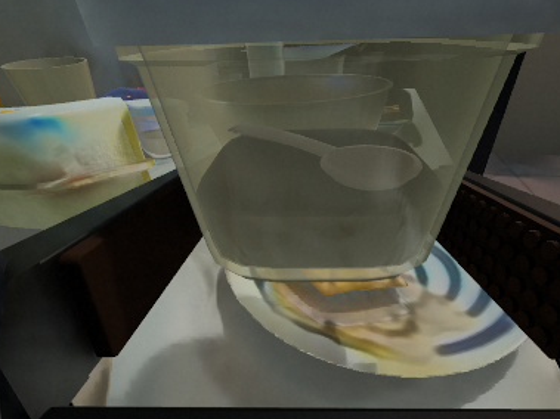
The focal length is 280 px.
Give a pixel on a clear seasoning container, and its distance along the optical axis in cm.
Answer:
(275, 146), 5.0 cm

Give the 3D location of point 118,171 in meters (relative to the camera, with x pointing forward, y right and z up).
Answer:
(0.209, -0.112, 0.025)

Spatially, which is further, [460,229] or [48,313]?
[460,229]

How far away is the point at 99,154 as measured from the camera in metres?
0.201

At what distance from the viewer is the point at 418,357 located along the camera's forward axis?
0.115 metres

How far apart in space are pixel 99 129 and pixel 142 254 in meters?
0.182

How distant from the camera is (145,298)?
0.058 m

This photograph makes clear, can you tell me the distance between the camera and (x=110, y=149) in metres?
0.208

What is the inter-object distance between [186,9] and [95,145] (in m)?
0.196

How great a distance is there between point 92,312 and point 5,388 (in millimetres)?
12

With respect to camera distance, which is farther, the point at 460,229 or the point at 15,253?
the point at 460,229

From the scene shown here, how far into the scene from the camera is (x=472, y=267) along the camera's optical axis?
0.204 ft

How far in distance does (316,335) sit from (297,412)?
124mm

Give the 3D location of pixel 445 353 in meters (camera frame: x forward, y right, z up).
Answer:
(0.116, 0.075, -0.065)

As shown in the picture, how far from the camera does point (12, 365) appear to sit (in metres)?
0.035

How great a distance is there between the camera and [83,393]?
4.67 inches

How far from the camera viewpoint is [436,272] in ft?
0.589
